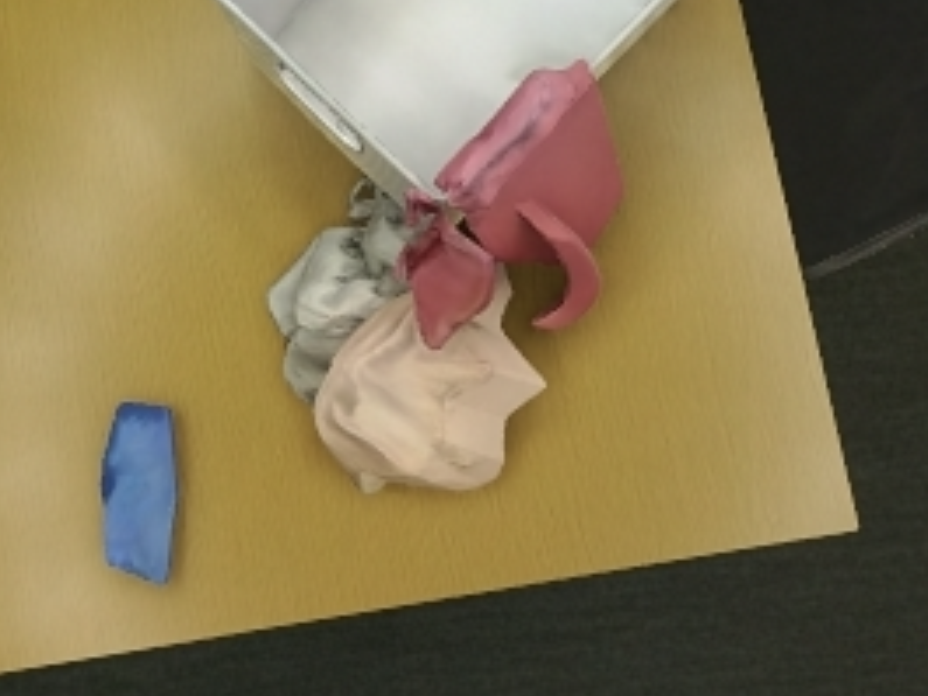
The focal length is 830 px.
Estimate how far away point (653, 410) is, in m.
0.729
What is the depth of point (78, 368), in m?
0.780
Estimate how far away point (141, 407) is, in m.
0.754
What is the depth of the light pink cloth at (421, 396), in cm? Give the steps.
Actual size ≈ 18.6 cm
Endpoints: (318, 433), (526, 360)
Apparent size = sqrt((526 - 318)^2 + (433 - 360)^2) = 220 px
Depth = focal length * actual size / apparent size = 830 * 18.6 / 220 = 70.2 cm
